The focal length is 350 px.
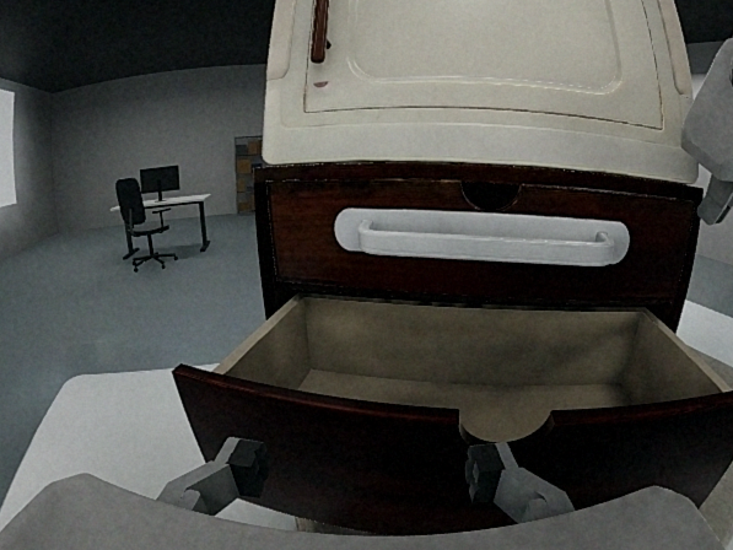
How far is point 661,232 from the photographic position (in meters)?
0.186

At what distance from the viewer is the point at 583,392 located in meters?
0.259

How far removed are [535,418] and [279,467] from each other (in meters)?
0.195

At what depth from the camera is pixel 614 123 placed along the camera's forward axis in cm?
18.4

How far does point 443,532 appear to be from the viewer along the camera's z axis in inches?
6.11

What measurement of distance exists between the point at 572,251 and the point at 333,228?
0.160 m

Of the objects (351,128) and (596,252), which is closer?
(596,252)

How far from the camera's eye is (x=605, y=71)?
18.0 cm

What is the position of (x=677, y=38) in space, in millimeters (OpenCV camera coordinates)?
(242, -181, 149)

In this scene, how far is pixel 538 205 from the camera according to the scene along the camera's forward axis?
0.206 metres

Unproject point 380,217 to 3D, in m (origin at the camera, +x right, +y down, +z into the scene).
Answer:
(0.009, -0.038, 0.232)

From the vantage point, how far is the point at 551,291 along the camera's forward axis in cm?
22.5

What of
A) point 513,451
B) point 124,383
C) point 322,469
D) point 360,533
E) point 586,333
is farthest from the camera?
point 124,383

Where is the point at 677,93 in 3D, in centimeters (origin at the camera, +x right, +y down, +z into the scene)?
(23.3, -13.3, 16.3)

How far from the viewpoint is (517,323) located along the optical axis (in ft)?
0.873

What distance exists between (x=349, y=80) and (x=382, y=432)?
0.729 feet

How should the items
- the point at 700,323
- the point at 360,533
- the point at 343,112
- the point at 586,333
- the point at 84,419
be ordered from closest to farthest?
the point at 360,533, the point at 343,112, the point at 586,333, the point at 84,419, the point at 700,323

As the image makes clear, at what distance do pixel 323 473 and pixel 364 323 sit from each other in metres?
0.154

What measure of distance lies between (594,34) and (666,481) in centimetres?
29.8

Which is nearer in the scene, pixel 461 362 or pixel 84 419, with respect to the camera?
pixel 461 362

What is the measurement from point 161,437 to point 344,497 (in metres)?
0.267

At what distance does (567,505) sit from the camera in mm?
79

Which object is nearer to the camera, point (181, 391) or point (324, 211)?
point (181, 391)
